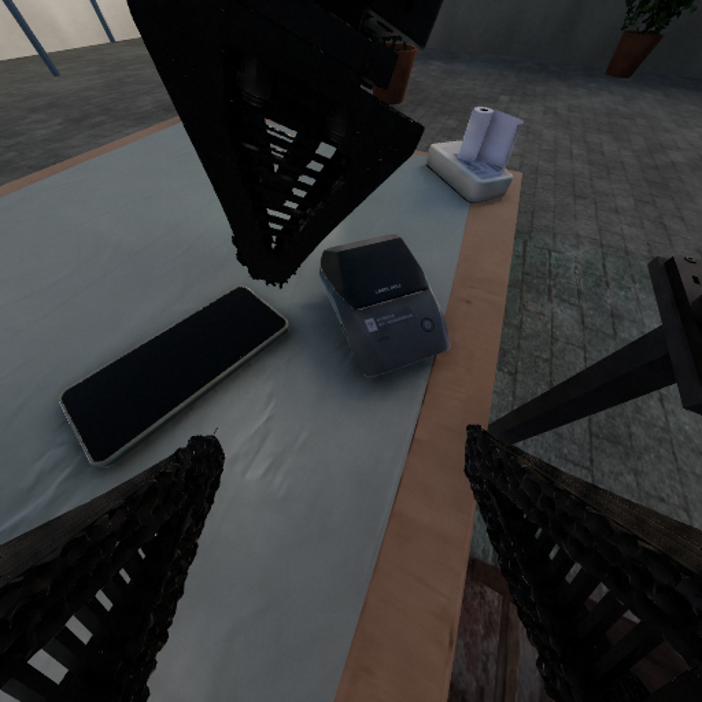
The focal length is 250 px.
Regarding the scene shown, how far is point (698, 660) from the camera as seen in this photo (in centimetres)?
3.4

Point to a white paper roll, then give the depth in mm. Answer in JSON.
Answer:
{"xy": [484, 130], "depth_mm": 358}

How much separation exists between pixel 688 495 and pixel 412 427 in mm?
967

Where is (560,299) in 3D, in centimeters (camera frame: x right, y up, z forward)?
(83.2, 20.5, 98.9)

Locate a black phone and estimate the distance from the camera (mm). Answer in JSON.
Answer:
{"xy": [202, 340], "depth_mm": 220}

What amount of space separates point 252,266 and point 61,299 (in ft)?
0.983

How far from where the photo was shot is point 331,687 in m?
0.124

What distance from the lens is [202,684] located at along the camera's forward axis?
124mm

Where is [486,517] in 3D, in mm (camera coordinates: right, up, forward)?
(45, -56, 83)

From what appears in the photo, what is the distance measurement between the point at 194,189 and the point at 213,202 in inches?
2.06

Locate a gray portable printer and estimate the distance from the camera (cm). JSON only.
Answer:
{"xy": [381, 317], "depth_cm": 19.8}

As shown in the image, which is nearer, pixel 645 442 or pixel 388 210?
pixel 388 210

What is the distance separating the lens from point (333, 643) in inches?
5.19

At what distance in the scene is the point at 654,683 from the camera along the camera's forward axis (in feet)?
0.933

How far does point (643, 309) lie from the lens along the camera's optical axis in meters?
0.970

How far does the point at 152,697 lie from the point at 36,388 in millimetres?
229

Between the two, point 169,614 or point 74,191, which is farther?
point 74,191

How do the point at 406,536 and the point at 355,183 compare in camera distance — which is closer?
the point at 355,183

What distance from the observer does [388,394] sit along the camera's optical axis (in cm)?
20.8

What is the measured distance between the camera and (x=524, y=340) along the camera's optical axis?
34.57 inches

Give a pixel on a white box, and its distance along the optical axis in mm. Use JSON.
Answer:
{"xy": [486, 183], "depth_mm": 354}
